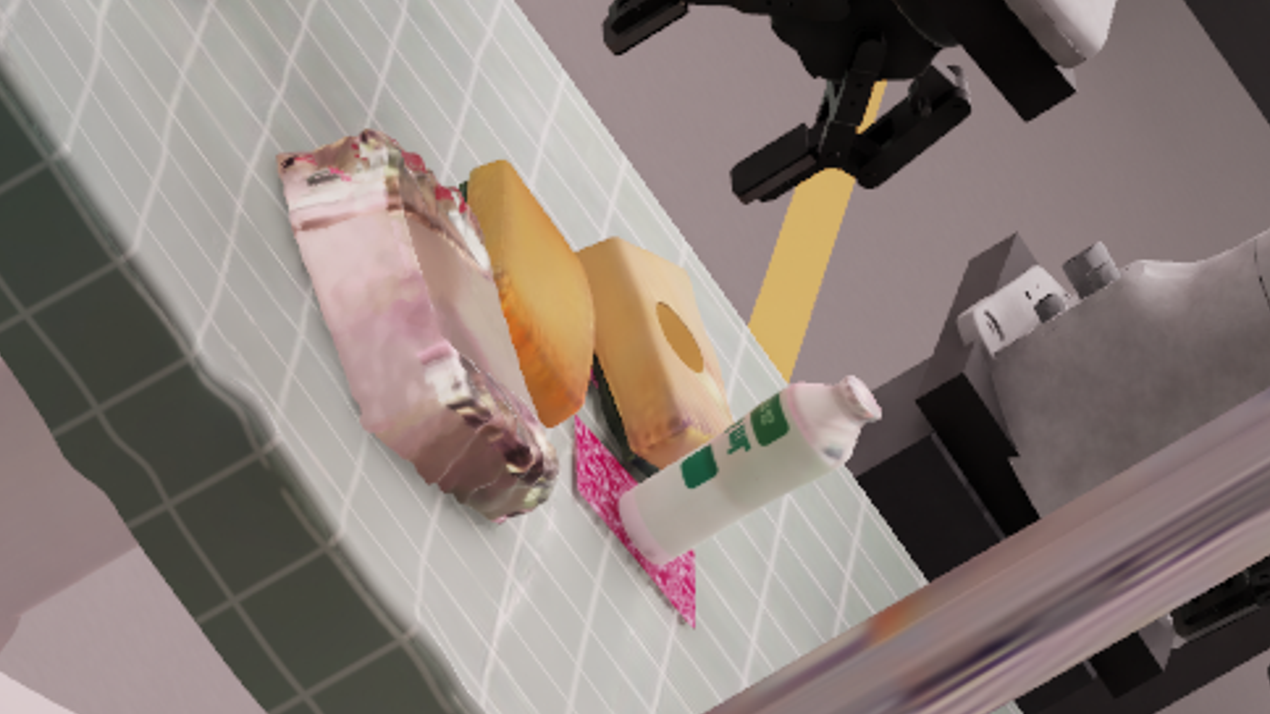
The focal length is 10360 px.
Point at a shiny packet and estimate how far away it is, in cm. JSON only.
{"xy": [436, 339], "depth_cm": 411.9}
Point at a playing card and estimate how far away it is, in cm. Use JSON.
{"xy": [594, 468], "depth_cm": 431.1}
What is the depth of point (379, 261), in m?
4.143
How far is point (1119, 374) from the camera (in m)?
4.760
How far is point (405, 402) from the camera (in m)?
4.099
